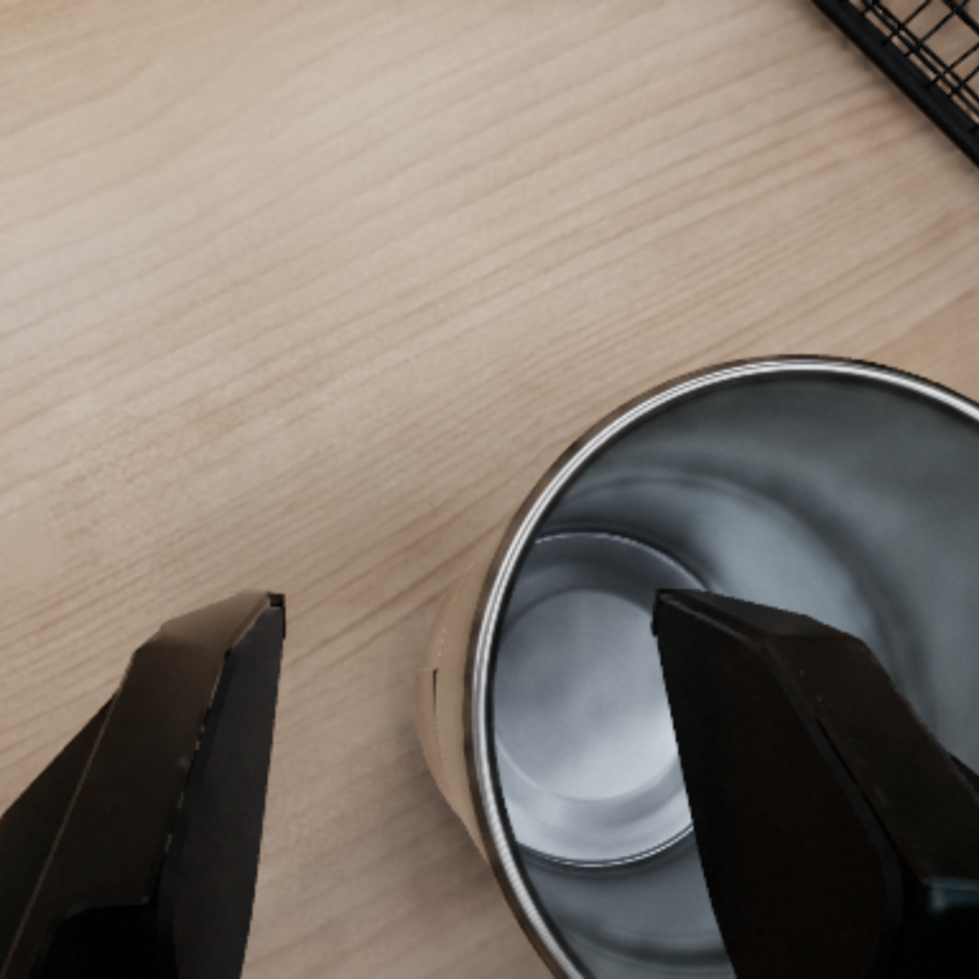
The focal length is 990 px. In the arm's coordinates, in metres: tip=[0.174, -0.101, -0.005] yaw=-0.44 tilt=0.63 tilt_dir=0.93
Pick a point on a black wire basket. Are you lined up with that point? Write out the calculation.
Black wire basket: pixel (936, 108)
Spot straight below the gripper: (398, 629)
Offset right in the picture ≈ 0.113 m
Offset up in the picture ≈ 0.110 m
Picture right, in the arm's axes = (cos(yaw), sin(yaw)) = (cos(-0.44), sin(-0.44)) = (0.905, -0.426)
Picture up, in the arm's axes = (-sin(yaw), cos(yaw)) = (0.426, 0.905)
Move = offset right × picture right + offset up × picture up = 0.113 × (0.905, -0.426) + 0.110 × (0.426, 0.905) = (0.149, 0.051) m
Goal = tip + move = (0.174, -0.101) + (0.149, 0.051) = (0.323, -0.050) m
Length of the move = √(0.149² + 0.051²) = 0.157 m
Lined up (within 0.02 m)? 0.157 ≥ 0.02, so no
